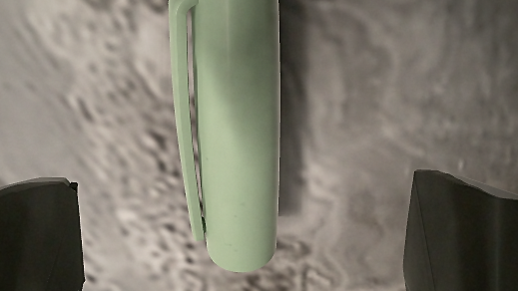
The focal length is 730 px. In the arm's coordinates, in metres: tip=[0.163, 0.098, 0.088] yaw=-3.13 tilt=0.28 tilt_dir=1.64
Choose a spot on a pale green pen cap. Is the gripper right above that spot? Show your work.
Pale green pen cap: at (249, 48)
Where the gripper would land: (246, 69)
Offset right in the image ≈ 0.001 m
Offset up in the image ≈ 0.004 m
Image right, in the arm's axes = (cos(yaw), sin(yaw)) = (cos(-3.13), sin(-3.13)) = (-1.000, -0.012)
Image up, in the arm's axes = (-sin(yaw), cos(yaw)) = (0.012, -1.000)
Move = offset right · image right + offset up · image up = 0.001 · (-1.000, -0.012) + 0.004 · (0.012, -1.000) = (-0.001, -0.004) m
New position = tip + move = (0.163, 0.098) + (-0.001, -0.004) = (0.162, 0.094) m
Length of the move = √((-0.001)² + (-0.004)²) = 0.004 m
Lined up (within 0.02 m)? 0.004 < 0.02, so yes
